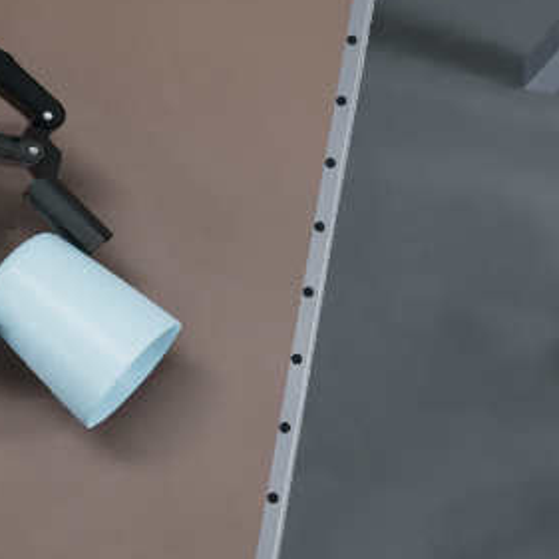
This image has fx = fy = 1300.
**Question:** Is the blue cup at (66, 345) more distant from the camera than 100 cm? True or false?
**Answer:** false

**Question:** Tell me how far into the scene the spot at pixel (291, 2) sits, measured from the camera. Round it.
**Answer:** about 78 cm

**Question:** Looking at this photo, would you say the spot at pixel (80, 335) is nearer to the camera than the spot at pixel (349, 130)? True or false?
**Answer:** true

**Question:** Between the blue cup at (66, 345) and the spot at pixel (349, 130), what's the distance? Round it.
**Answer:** about 23 cm

